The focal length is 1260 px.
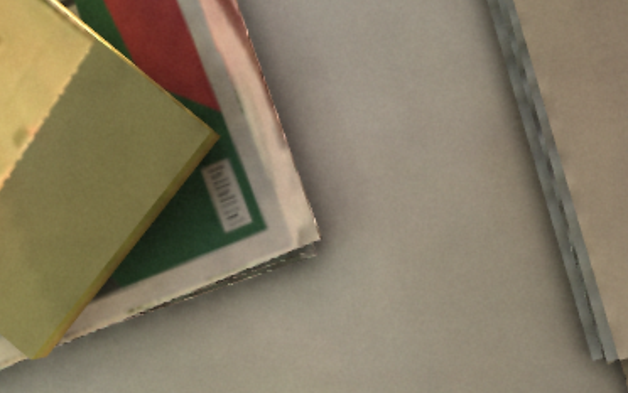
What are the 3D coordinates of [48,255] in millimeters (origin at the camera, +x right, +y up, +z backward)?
(-118, -26, -563)

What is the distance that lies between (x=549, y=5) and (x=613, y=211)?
0.09m

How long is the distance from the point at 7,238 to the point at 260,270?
4.49 inches

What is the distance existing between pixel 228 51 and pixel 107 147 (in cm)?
7.0

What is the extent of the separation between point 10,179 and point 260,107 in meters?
0.12

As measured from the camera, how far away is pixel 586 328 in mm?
552

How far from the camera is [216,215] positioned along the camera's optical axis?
57.0 centimetres

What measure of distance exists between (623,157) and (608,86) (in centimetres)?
3.2

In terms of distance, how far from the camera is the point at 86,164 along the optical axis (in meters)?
0.56

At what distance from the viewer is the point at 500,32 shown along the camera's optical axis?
0.56 metres

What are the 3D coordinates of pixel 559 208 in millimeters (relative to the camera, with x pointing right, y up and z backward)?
(108, -5, -555)

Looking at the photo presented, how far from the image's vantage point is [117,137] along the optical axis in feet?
1.83

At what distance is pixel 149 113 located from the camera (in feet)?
1.83

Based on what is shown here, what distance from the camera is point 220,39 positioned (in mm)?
573

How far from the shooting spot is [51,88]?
1.856ft

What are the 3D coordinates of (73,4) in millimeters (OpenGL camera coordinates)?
(-111, 89, -586)

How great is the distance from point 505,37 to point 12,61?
222 mm

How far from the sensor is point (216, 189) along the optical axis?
22.46 inches
